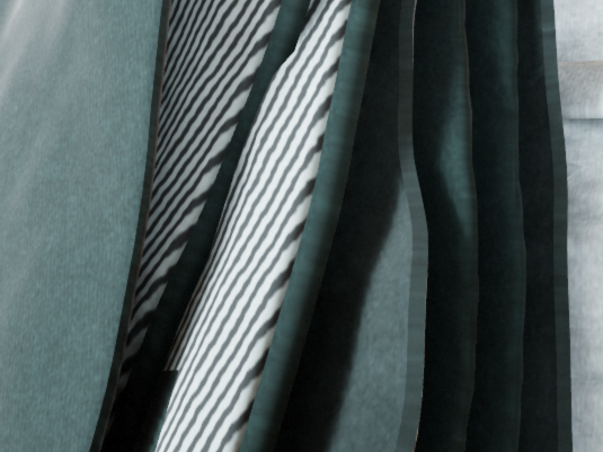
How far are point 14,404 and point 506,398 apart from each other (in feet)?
0.172

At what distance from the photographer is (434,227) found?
12.4 centimetres

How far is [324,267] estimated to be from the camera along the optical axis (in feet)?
0.376

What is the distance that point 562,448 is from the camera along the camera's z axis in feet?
0.420

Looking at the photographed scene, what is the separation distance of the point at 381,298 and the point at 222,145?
0.026m

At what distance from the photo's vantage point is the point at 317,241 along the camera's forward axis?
115 millimetres

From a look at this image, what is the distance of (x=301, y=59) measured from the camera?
0.127m

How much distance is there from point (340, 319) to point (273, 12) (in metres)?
0.036

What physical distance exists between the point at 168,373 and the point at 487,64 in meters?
0.054

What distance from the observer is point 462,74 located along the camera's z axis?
13.2cm

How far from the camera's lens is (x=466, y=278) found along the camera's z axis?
0.119 m

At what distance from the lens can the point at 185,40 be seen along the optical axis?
0.135 meters

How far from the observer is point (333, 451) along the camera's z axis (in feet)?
0.361

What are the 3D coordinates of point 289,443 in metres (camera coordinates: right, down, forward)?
(-0.001, 0.022, 0.115)

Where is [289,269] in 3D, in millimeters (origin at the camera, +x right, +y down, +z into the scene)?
(-1, 4, 115)

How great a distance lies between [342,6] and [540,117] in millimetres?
29

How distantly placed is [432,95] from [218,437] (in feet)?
0.159

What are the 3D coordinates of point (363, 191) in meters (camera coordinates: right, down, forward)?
(0.007, -0.004, 0.127)
